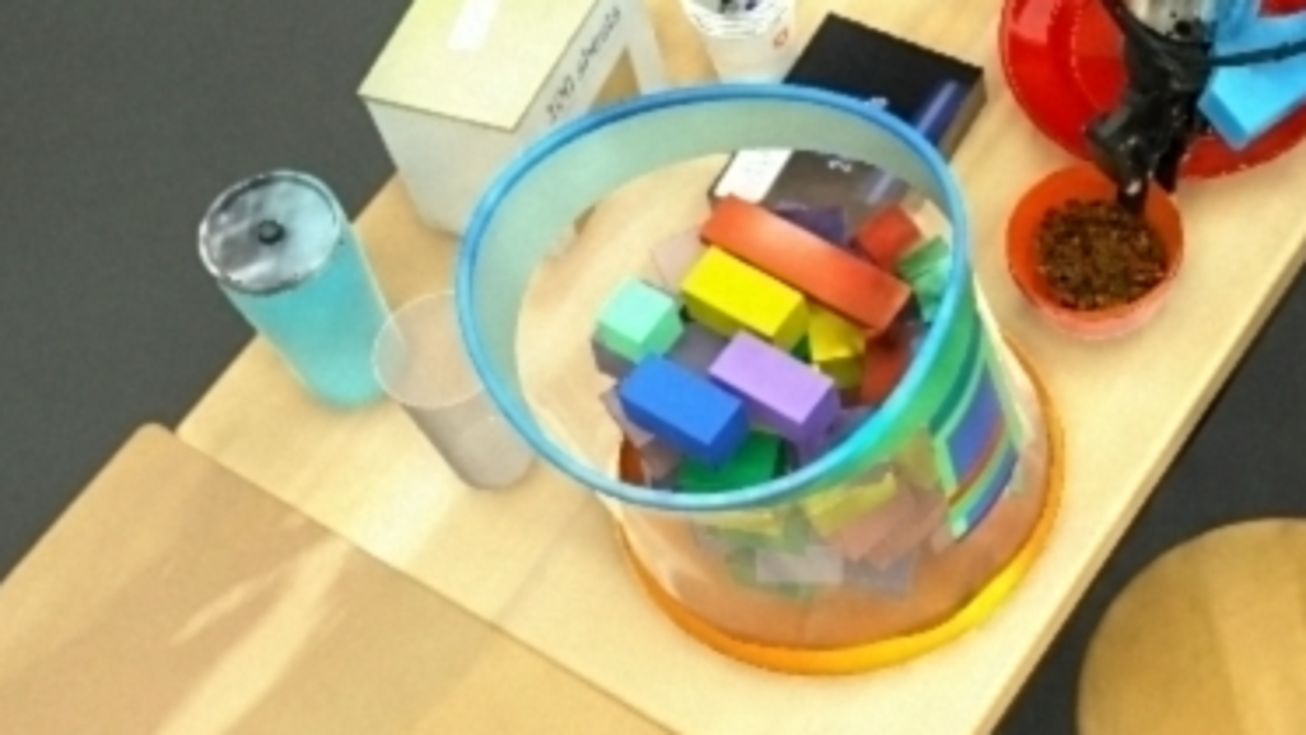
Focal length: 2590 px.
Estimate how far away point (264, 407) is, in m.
1.78
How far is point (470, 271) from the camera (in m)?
1.50
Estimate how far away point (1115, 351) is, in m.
1.75
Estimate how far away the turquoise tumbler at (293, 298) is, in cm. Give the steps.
Physical size ≈ 8.3 cm
Edge pixels: (255, 325), (363, 252)
Apparent size = sqrt((363 - 255)^2 + (325 - 252)^2) = 130 px
Distance = focal length * physical size / apparent size = 2590 * 8.3 / 130 = 165.4 cm
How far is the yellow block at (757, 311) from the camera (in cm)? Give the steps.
Physical size ≈ 7.5 cm
Edge pixels: (690, 275), (802, 335)
Apparent size = sqrt((802 - 690)^2 + (335 - 275)^2) = 127 px
Distance = focal length * physical size / apparent size = 2590 * 7.5 / 127 = 153.0 cm
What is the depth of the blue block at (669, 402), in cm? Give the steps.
Physical size ≈ 7.6 cm
Edge pixels: (626, 378), (741, 443)
Apparent size = sqrt((741 - 626)^2 + (443 - 378)^2) = 132 px
Distance = focal length * physical size / apparent size = 2590 * 7.6 / 132 = 149.1 cm
